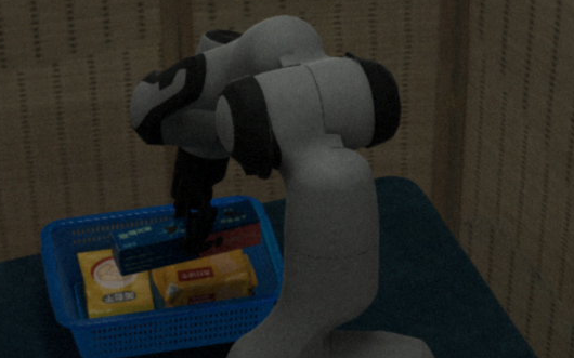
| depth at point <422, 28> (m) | 3.68 |
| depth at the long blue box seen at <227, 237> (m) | 2.89 |
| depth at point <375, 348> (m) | 2.35 |
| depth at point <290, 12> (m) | 3.63 |
